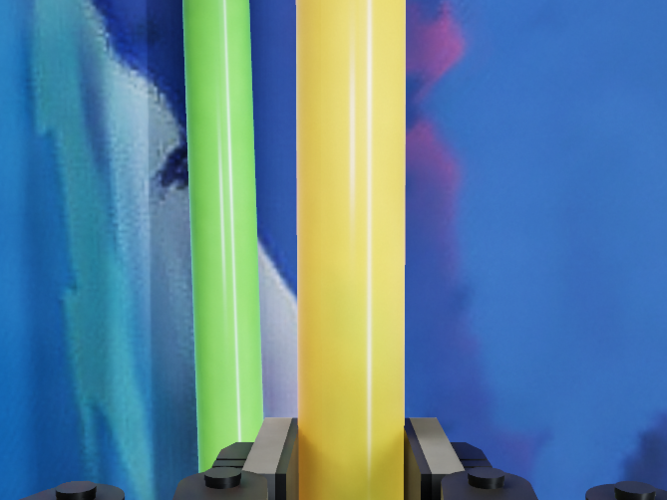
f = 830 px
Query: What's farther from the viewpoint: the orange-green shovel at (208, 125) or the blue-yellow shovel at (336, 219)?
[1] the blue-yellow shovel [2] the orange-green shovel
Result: [2] the orange-green shovel
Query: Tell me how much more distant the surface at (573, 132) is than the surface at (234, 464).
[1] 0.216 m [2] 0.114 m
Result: [2] 0.114 m
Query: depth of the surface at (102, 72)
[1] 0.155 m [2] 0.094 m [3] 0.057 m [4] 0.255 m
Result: [4] 0.255 m
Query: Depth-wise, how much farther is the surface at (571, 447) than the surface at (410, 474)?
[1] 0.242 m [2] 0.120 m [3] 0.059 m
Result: [2] 0.120 m
